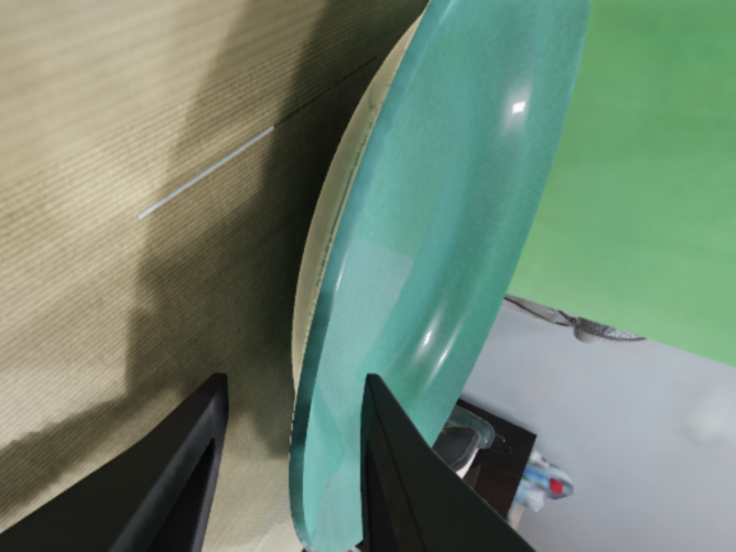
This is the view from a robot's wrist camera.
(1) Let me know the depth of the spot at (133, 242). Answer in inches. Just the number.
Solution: 3.5
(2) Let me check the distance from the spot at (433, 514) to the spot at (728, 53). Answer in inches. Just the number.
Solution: 12.6
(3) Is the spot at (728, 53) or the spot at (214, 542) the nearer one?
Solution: spot at (214, 542)
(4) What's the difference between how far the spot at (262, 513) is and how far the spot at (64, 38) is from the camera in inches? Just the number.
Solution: 4.9
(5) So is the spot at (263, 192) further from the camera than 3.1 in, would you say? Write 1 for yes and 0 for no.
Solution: 1
